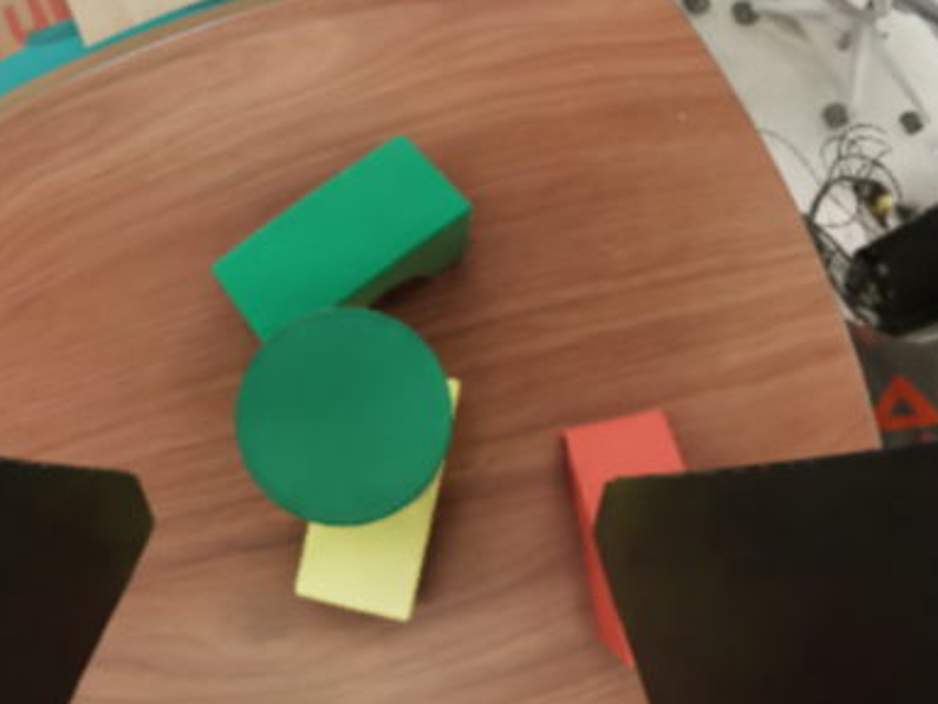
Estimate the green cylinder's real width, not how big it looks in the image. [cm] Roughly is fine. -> 3 centimetres
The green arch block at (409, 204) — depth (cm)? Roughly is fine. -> 13 centimetres
